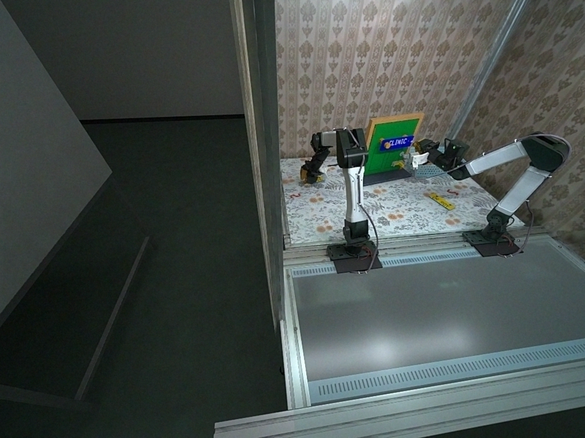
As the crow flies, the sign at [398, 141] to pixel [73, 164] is 163 cm.
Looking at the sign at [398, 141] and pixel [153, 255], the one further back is pixel [153, 255].
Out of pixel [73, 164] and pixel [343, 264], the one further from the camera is pixel [73, 164].
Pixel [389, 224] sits 103 cm from the camera.
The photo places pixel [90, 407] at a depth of 110 cm.
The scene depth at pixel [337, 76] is 117 cm.
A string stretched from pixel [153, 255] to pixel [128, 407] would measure 101 cm.
